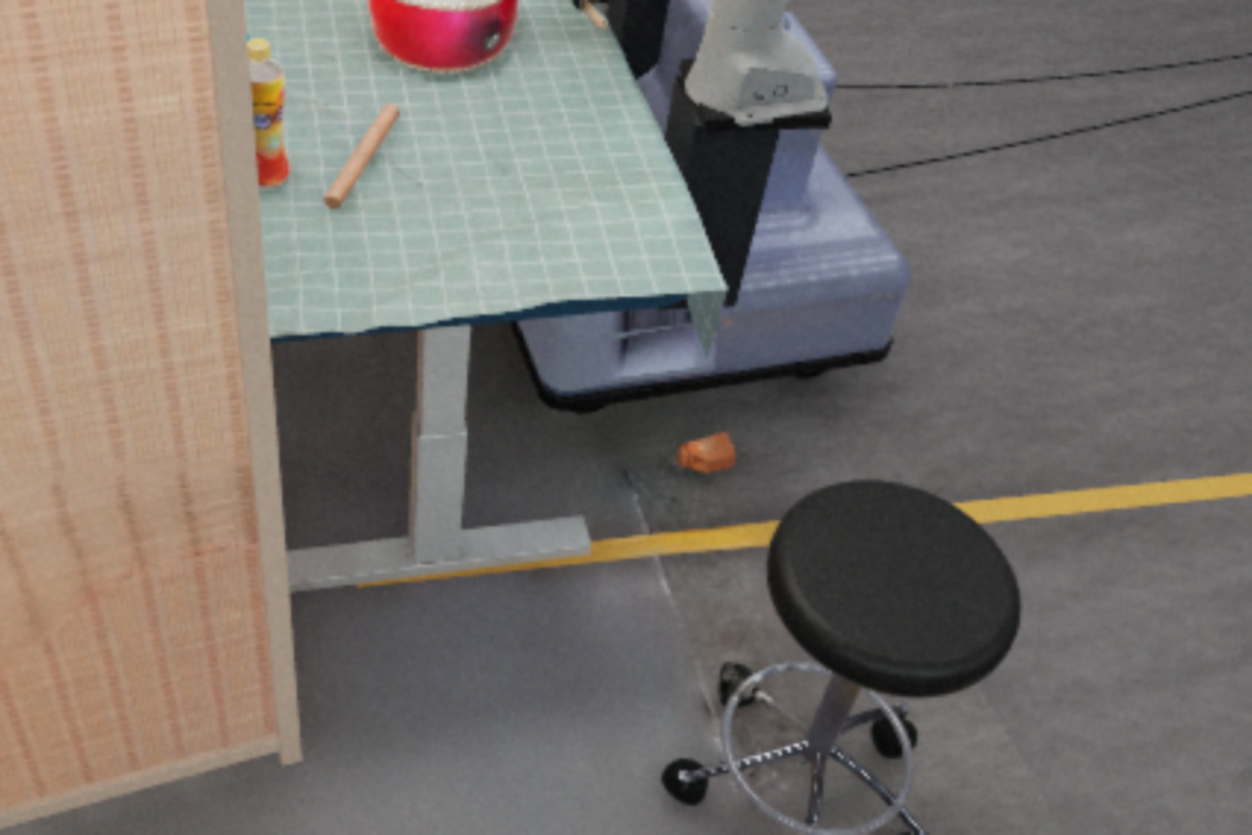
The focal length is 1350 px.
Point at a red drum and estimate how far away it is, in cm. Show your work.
Location: (433, 19)
Endpoints: (370, 12), (516, 16)
Size in pixels = √((516 - 370)² + (16 - 12)²) = 146 px
True size ≈ 23.0 cm
Depth = focal length · true size / size in pixels = 1350 · 23.0 / 146 = 212.7 cm
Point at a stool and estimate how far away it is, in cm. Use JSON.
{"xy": [862, 598], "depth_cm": 167.0}
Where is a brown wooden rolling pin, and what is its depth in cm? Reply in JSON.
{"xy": [377, 136], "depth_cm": 197.8}
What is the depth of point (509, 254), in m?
1.838
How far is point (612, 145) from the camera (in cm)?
203.3
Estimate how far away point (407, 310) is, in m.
1.742
